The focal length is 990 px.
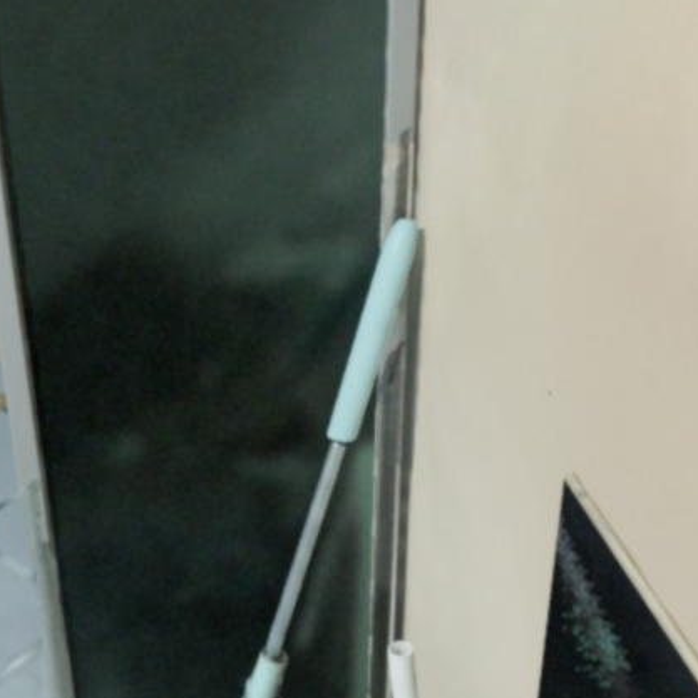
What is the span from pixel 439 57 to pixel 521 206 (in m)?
0.269

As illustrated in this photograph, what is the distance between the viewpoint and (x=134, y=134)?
40.48 inches

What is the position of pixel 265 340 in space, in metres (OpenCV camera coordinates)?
(-0.101, -0.011, 1.195)

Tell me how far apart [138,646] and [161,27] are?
824 mm

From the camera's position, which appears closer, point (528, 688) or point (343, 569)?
point (528, 688)

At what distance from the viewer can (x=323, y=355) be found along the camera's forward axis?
4.036 feet

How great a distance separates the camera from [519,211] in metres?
0.849

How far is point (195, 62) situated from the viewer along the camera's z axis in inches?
39.81

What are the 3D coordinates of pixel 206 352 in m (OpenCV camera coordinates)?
(-0.170, 0.004, 1.179)

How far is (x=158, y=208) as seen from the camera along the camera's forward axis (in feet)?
3.528

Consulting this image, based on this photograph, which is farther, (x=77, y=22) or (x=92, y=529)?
(x=92, y=529)

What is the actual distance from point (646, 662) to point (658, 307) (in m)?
0.235

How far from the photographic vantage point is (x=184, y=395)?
1.198m

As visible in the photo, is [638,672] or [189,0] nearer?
[638,672]

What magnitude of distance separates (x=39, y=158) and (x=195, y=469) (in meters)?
0.446

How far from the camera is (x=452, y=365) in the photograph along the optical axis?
42.98 inches

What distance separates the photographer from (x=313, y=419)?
1.270 m
